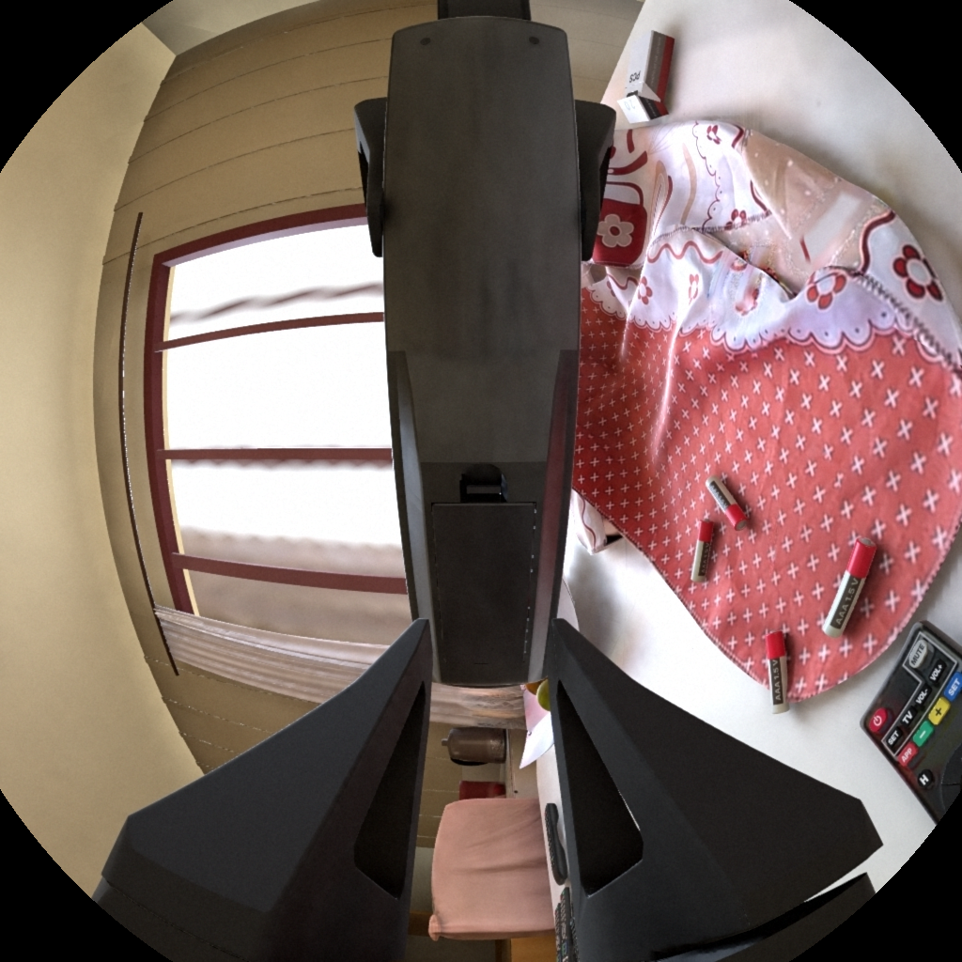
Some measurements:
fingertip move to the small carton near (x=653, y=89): 5.8 inches right, then 12.4 inches up, then 9.4 inches forward
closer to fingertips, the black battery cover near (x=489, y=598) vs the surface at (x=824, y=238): The black battery cover near (x=489, y=598)
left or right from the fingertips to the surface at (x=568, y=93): Right
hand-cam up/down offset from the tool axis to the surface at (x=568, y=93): 5.4 inches up
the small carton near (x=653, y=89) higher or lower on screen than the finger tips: Higher
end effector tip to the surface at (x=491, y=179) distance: 4.3 inches
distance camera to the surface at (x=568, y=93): 2.5 inches
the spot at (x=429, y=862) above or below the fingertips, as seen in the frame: Below
